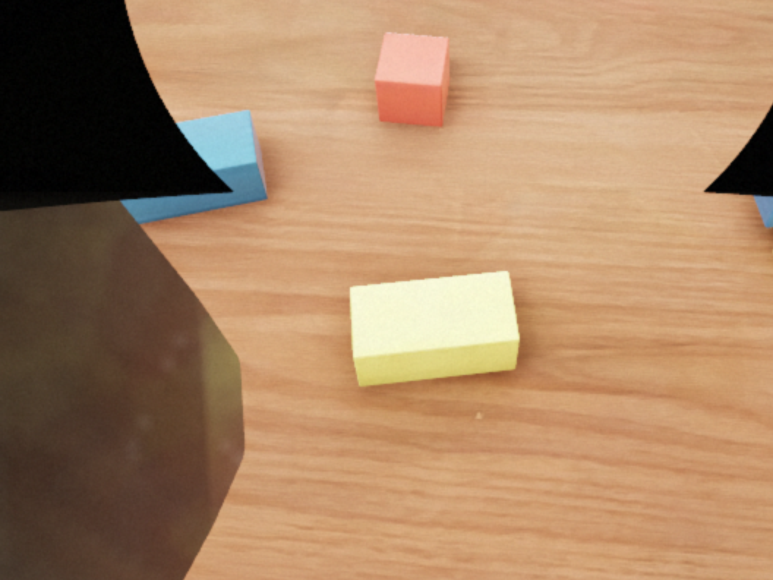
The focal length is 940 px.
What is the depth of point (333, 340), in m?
0.370
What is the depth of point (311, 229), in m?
0.400
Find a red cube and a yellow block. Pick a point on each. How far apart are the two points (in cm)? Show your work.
Red cube: at (403, 90), depth: about 41.3 cm
Yellow block: at (406, 337), depth: about 33.9 cm
Difference in the image plane: about 9.5 cm
Depth difference = 41.3 - 33.9 = 7.4 cm
Distance = sqrt(difference in the image plane^2 + depth difference^2) = sqrt(9.5^2 + 7.4^2) = 12.0 cm
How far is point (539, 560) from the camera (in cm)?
32.2
